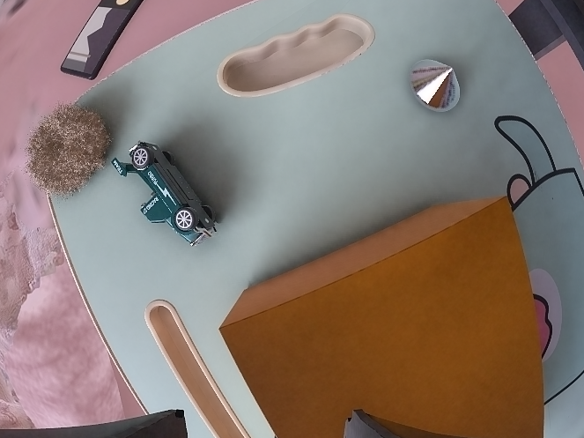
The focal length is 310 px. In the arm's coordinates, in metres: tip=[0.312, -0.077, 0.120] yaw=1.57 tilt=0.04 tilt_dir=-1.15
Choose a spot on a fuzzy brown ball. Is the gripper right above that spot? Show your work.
Fuzzy brown ball: at (59, 144)
Going straight down, the gripper lands at: (271, 385)
Error right in the image ≈ -0.144 m
Error up in the image ≈ 0.114 m
Image right, in the arm's axes = (cos(yaw), sin(yaw)) = (cos(1.57), sin(1.57)) = (0.001, 1.000)
Image up, in the arm's axes = (-sin(yaw), cos(yaw)) = (-1.000, 0.001)
Move = error right · image right + error up · image up = -0.144 · (0.001, 1.000) + 0.114 · (-1.000, 0.001) = (-0.114, -0.144) m
Goal = tip + move = (0.312, -0.077) + (-0.114, -0.144) = (0.198, -0.221) m
Distance to move = √((-0.114)² + (-0.144)²) = 0.184 m
Lined up (within 0.02 m)? 0.184 ≥ 0.02, so no
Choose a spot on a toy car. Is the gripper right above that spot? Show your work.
Toy car: at (168, 189)
Going straight down, the gripper lands at: (271, 385)
Error right in the image ≈ -0.055 m
Error up in the image ≈ 0.078 m
Image right, in the arm's axes = (cos(yaw), sin(yaw)) = (cos(1.57), sin(1.57)) = (0.001, 1.000)
Image up, in the arm's axes = (-sin(yaw), cos(yaw)) = (-1.000, 0.001)
Move = error right · image right + error up · image up = -0.055 · (0.001, 1.000) + 0.078 · (-1.000, 0.001) = (-0.078, -0.055) m
Goal = tip + move = (0.312, -0.077) + (-0.078, -0.055) = (0.234, -0.132) m
Distance to move = √((-0.078)² + (-0.055)²) = 0.095 m
Lined up (within 0.02 m)? 0.095 ≥ 0.02, so no
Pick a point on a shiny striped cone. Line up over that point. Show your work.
Shiny striped cone: at (427, 85)
Going straight down, the gripper lands at: (271, 385)
Error right in the image ≈ 0.092 m
Error up in the image ≈ 0.145 m
Image right, in the arm's axes = (cos(yaw), sin(yaw)) = (cos(1.57), sin(1.57)) = (0.001, 1.000)
Image up, in the arm's axes = (-sin(yaw), cos(yaw)) = (-1.000, 0.001)
Move = error right · image right + error up · image up = 0.092 · (0.001, 1.000) + 0.145 · (-1.000, 0.001) = (-0.145, 0.092) m
Goal = tip + move = (0.312, -0.077) + (-0.145, 0.092) = (0.167, 0.015) m
Distance to move = √((-0.145)² + 0.092²) = 0.172 m
Lined up to begin with (within 0.02 m)? 0.172 ≥ 0.02, so no
